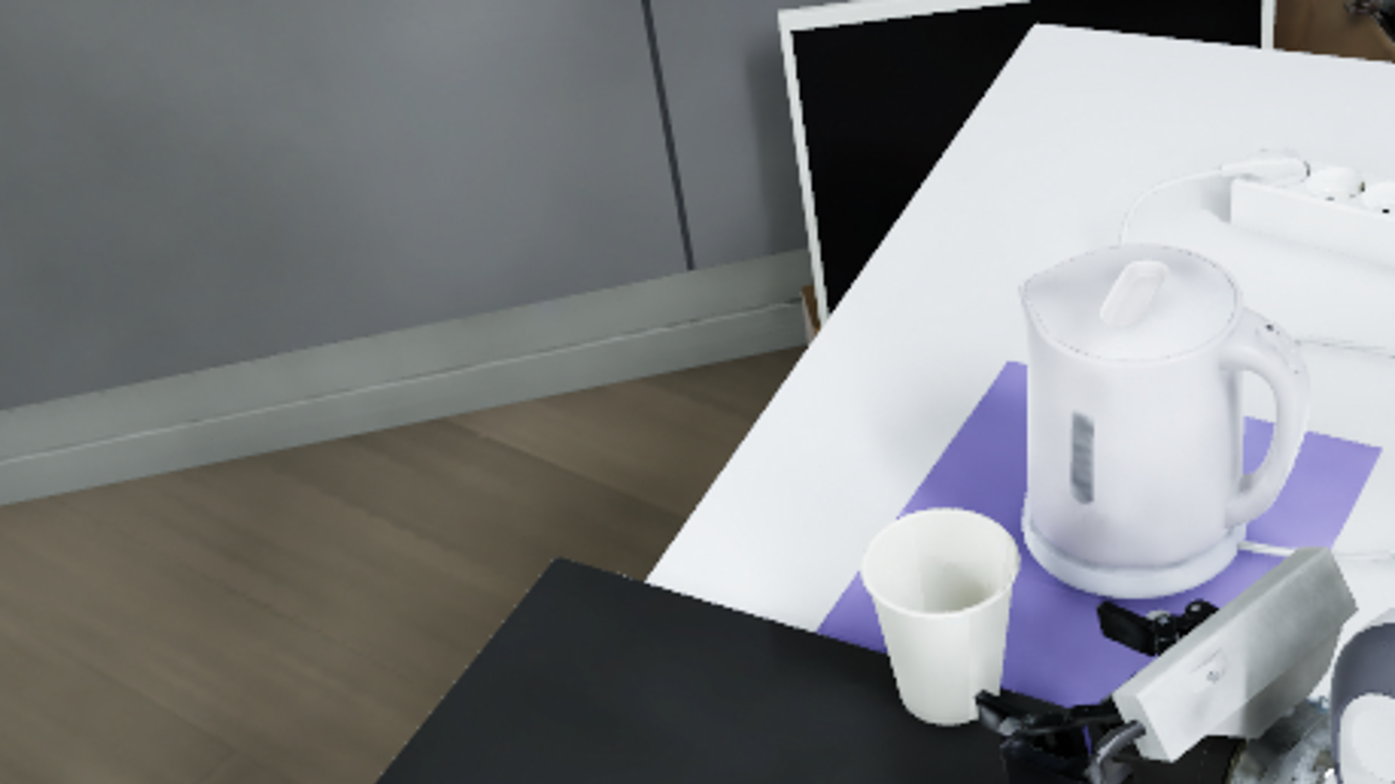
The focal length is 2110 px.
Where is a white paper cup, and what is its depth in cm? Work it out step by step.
Pixel: (952, 642)
Endpoints: (939, 508), (939, 722)
Apparent size = 722 - 508 = 214 px
Actual size ≈ 12.6 cm
Depth = focal length * actual size / apparent size = 2110 * 12.6 / 214 = 124.2 cm
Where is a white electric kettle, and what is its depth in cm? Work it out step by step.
Pixel: (1104, 433)
Endpoints: (1159, 243), (1173, 561)
Apparent size = sqrt((1173 - 1159)^2 + (561 - 243)^2) = 318 px
Actual size ≈ 19.2 cm
Depth = focal length * actual size / apparent size = 2110 * 19.2 / 318 = 127.4 cm
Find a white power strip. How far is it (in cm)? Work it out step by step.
Pixel: (1326, 202)
Endpoints: (1307, 245), (1328, 164)
Apparent size = sqrt((1328 - 1307)^2 + (245 - 164)^2) = 84 px
Actual size ≈ 6.1 cm
Depth = focal length * actual size / apparent size = 2110 * 6.1 / 84 = 153.2 cm
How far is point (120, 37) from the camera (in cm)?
232.8
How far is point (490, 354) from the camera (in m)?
2.69
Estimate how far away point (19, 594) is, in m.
2.62
